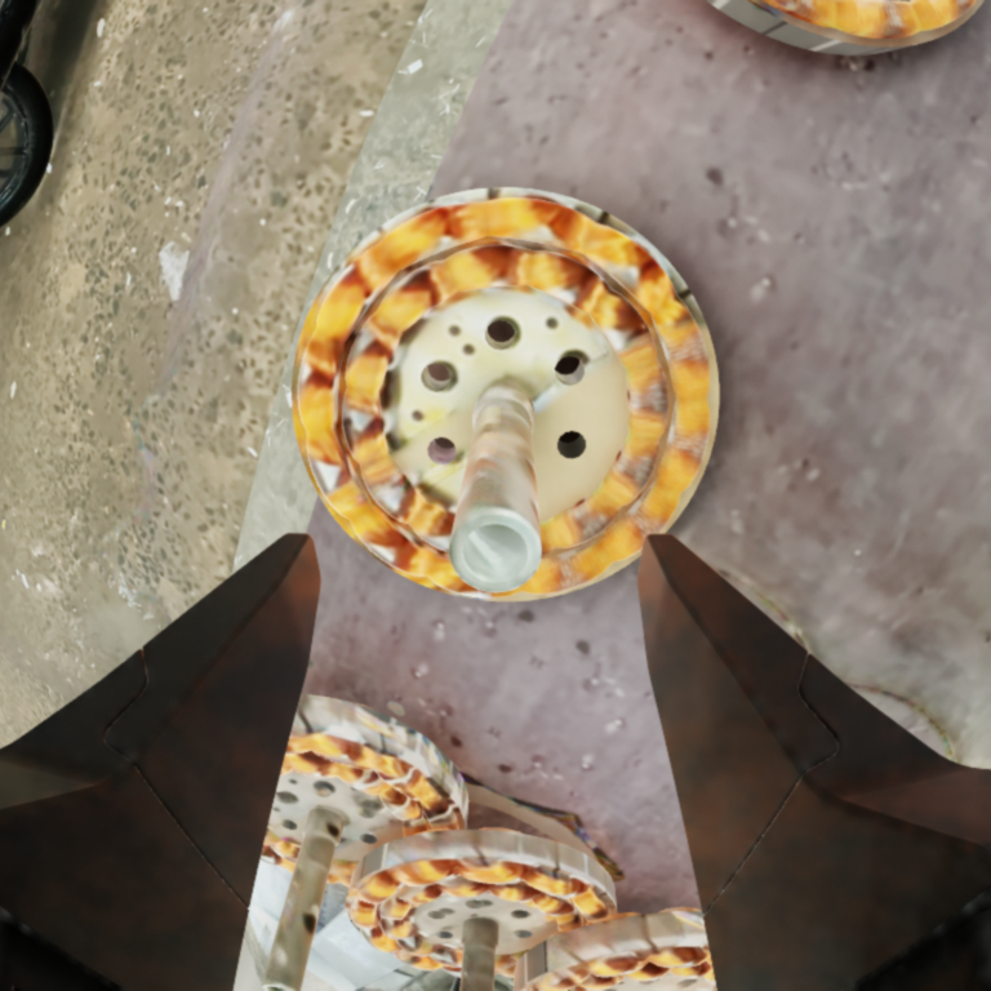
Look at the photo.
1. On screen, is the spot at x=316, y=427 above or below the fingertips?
The spot at x=316, y=427 appears above the fingertips in the photo.
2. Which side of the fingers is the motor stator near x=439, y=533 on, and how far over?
I'd say 0.6 in to the left.
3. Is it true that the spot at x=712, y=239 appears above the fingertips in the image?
Yes.
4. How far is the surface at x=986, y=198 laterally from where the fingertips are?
My estimate is 6.2 in to the right.
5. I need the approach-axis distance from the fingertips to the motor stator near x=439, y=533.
2.9 in along the approach axis.
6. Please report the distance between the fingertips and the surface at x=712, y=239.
About 5.5 in from the surface at x=712, y=239.
